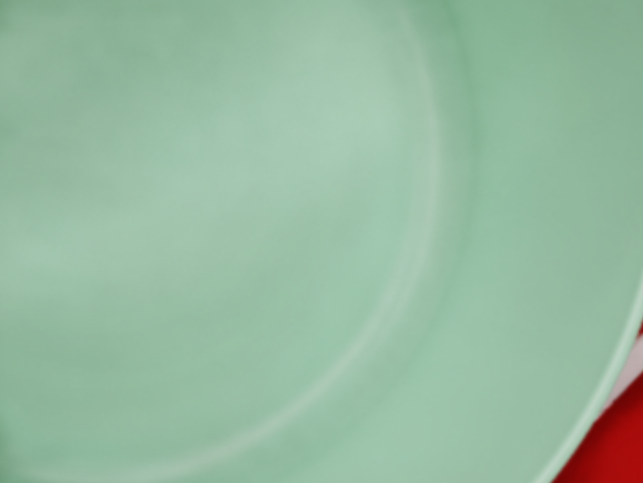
> Range to point (417, 199) in meters?
0.221
> Point (243, 159) — depth in meters?
0.218
> Depth estimate for point (173, 343), please. Give it in meters.
0.215
> What's the distance from my viewpoint to point (227, 397) in meters?
0.216
> Find the distance between point (157, 347) and the camera. Give it in meters.
0.215
> If I'm looking through this camera, how far away is point (377, 217) in meters?
0.220
